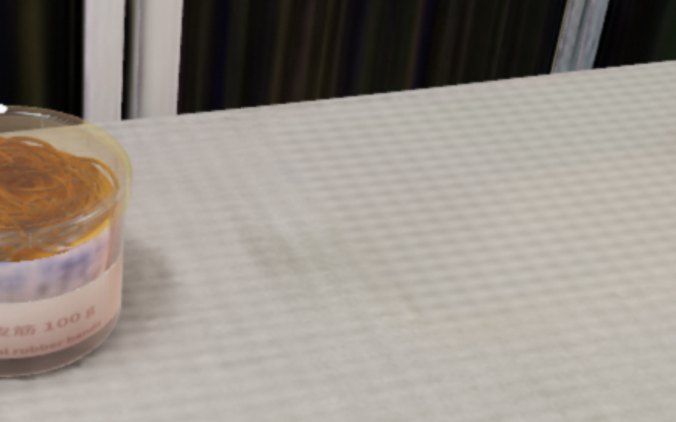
Could you check if the clear jar at 72,311 is closer to the camera than 690mm?
A: No B: Yes
Answer: B: Yes
Does the point at 572,115 sit beyond the 1500mm mark from the camera?
A: Yes B: No
Answer: B: No
closer to camera: the point at 182,216 or the point at 672,157?
A: the point at 672,157 B: the point at 182,216
Answer: B: the point at 182,216
Relative to the camera, is the point at 115,415 farther off than the point at 373,112?
A: Yes B: No
Answer: B: No
